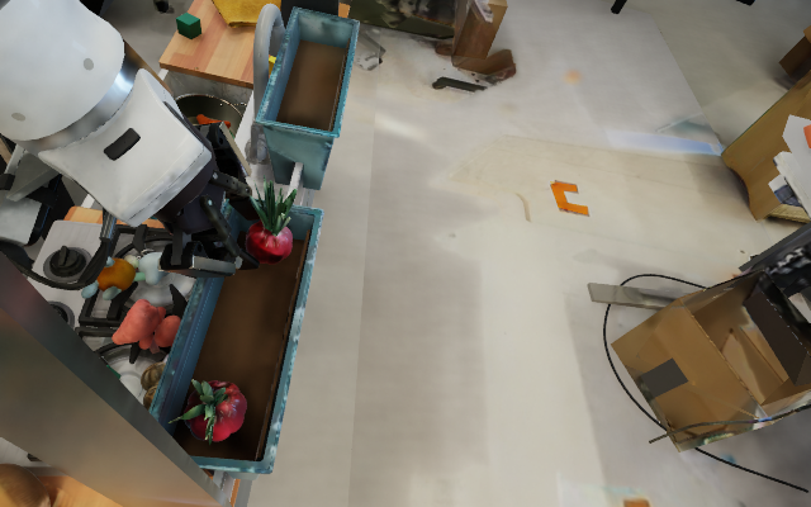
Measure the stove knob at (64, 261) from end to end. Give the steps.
Actual span ≈ 3.4 cm
Edges: (55, 252), (77, 273)
Span in the image = √((77 − 55)² + (273 − 252)²) = 30 px
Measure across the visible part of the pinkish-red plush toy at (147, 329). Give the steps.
Actual span ≈ 4.6 cm
Edges: (139, 347), (157, 308)
Span in the image = √((157 − 139)² + (347 − 308)²) = 43 px
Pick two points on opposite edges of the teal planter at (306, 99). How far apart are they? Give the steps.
Actual span ≈ 10.1 cm
Edges: (265, 90), (344, 107)
Span in the image = √((344 − 265)² + (107 − 90)²) = 81 px
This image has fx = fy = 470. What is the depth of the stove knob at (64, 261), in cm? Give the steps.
Depth = focal length × actual span ÷ span in the image = 470 × 3.4 ÷ 30 = 53.3 cm
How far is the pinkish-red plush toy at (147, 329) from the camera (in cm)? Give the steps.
Depth = focal length × actual span ÷ span in the image = 470 × 4.6 ÷ 43 = 50.3 cm
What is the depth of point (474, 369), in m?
1.273
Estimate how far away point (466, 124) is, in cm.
185.4
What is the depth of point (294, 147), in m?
0.602
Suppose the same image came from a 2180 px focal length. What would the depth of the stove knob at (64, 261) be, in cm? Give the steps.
Depth = focal length × actual span ÷ span in the image = 2180 × 3.4 ÷ 30 = 247.1 cm
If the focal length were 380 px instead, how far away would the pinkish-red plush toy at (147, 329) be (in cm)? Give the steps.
Depth = focal length × actual span ÷ span in the image = 380 × 4.6 ÷ 43 = 40.7 cm
